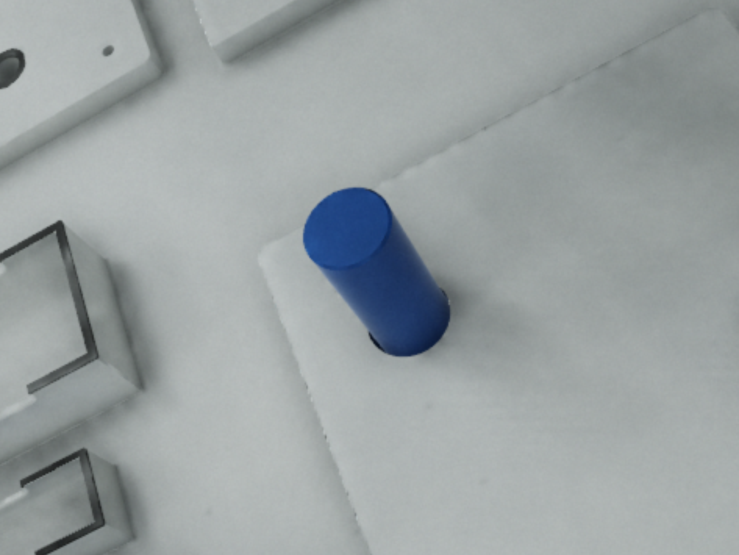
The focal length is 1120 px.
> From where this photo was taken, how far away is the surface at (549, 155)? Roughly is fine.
23 cm
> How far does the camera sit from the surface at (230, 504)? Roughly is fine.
23 cm
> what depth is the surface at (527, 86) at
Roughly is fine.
25 cm
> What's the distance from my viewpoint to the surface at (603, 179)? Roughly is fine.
22 cm
